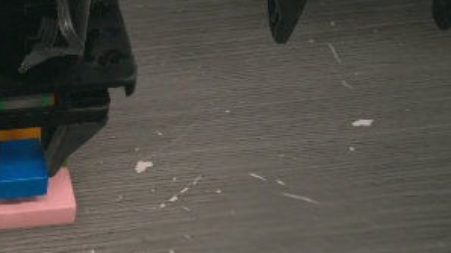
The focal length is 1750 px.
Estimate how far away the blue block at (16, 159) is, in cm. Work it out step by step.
True span ≈ 3.2 cm
Endpoints: (14, 139), (20, 196)
Apparent span = √((20 - 14)² + (196 - 139)²) = 57 px
Distance = focal length × true span / apparent span = 1750 × 3.2 / 57 = 98.2 cm
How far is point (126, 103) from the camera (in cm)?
102.5
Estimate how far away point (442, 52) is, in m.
1.06
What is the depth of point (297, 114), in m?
1.03
